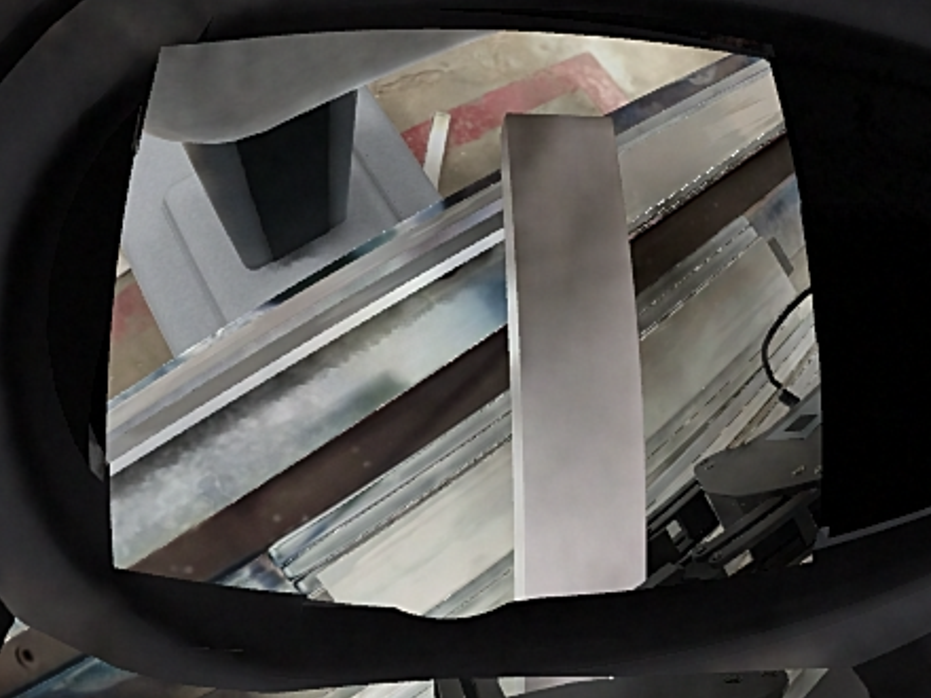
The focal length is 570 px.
For the next grasp on point column 637, row 269, shift left or shift right?
Answer:
right
What lateral offset separates point column 426, row 307 from the gripper's fingertips, in centimetres? Digits only. Count right as positive.
Answer:
-5.6
What's the image-vertical offset of point column 637, row 269 from the gripper's line in the wrist camera, in centimetres? Digits only. Use signs: + is down.
Answer:
-18.0
Find the distance between point column 637, row 269 and the camera. [centimetres] Digits only.
Answer:
33.9
